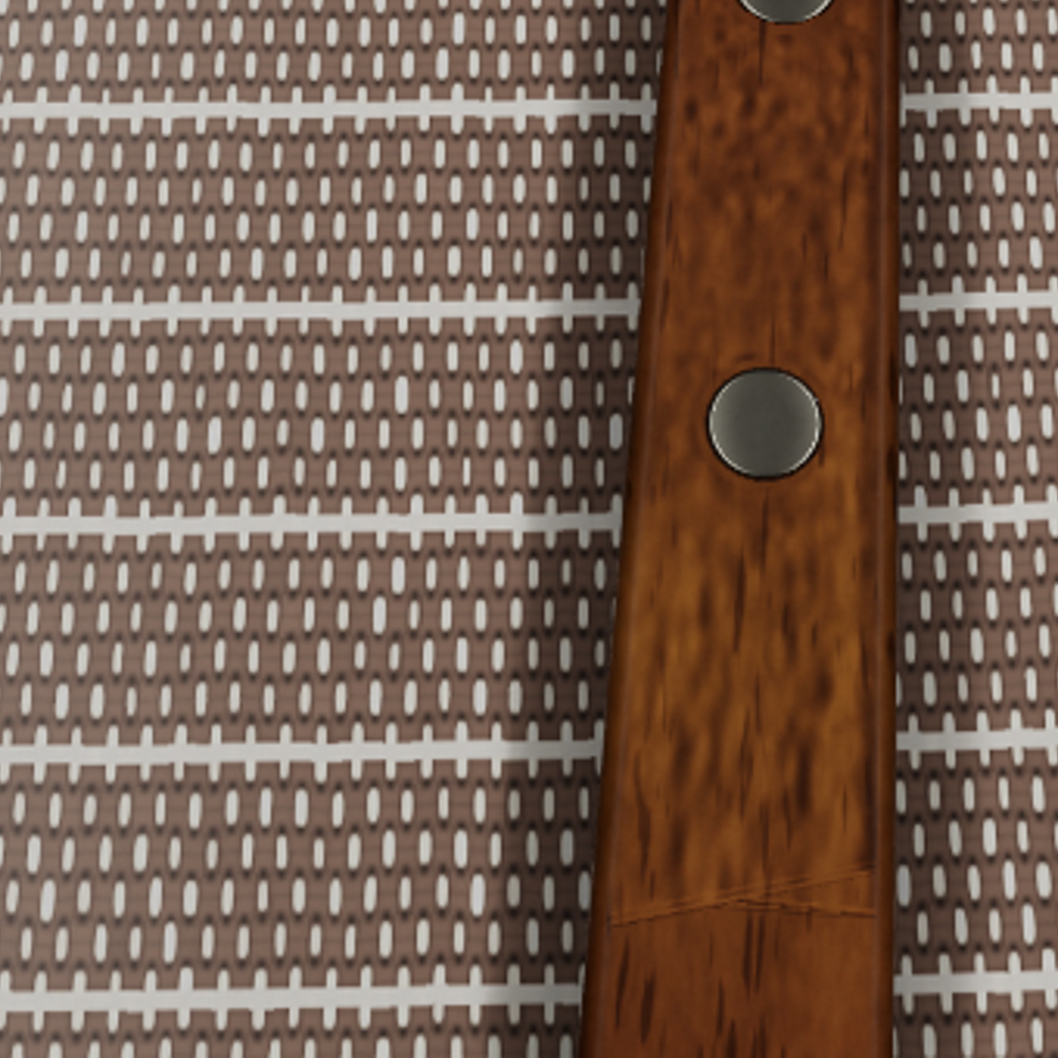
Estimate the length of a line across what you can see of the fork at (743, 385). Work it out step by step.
True size: about 1.4 cm
Edges: (632, 382), (899, 391)
Apparent size = sqrt((899 - 632)^2 + (391 - 382)^2) = 267 px
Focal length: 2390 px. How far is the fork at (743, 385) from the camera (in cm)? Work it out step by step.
Distance from the camera = focal length * true size / apparent size = 2390 * 1.4 / 267 = 12.5 cm
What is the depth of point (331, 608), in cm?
13.3
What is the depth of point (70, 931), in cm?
12.7
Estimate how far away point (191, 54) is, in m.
0.144
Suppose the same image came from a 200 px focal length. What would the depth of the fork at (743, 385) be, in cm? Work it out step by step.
Distance from the camera = focal length * true size / apparent size = 200 * 1.4 / 267 = 1.0 cm
